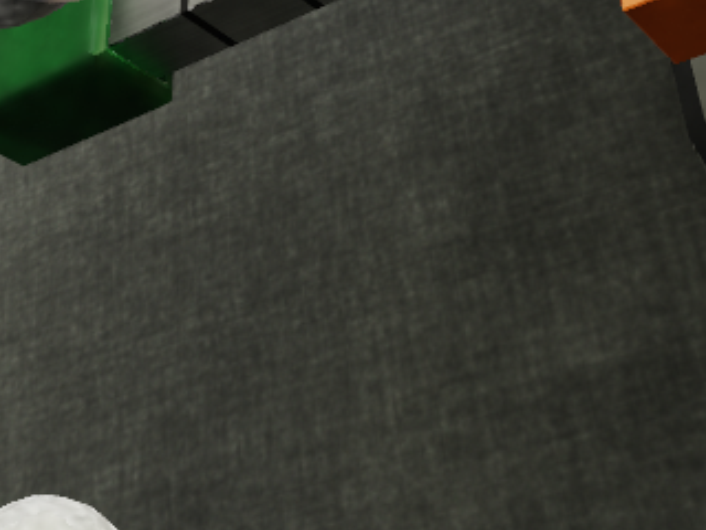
(1) Give me the range from the camera to point <702, 12>.
(A) 27.7 centimeters
(B) 40.7 centimeters
(C) 12.9 centimeters
(D) 18.9 centimeters
Solution: D
(2) Range to the handle at pixel <14, 87>?
(A) 25.5 centimeters
(B) 51.5 centimeters
Solution: A
(3) which is nearer, point <296, 352> or the bar at pixel <201, 20>
(A) the bar at pixel <201, 20>
(B) point <296, 352>
Solution: A
(4) the depth at point <565, 270>?
(A) 65.6 centimeters
(B) 31.5 centimeters
Solution: B
(5) how far away is point <504, 312> from the camera in this shot
(A) 13.0 centimeters
(B) 49.6 centimeters
(C) 20.3 centimeters
(D) 31.7 centimeters
Solution: D
(6) Is point <73, 436> less than 20 centimeters from the camera?
(A) Yes
(B) No
Solution: B
(7) What's the spatial distance between point <702, 12> and the bar at pixel <201, 20>?
(A) 9.2 centimeters
(B) 4.6 centimeters
Solution: A
(8) Estimate the distance between the camera and point <243, 414>.
(A) 66.0 centimeters
(B) 33.5 centimeters
Solution: B
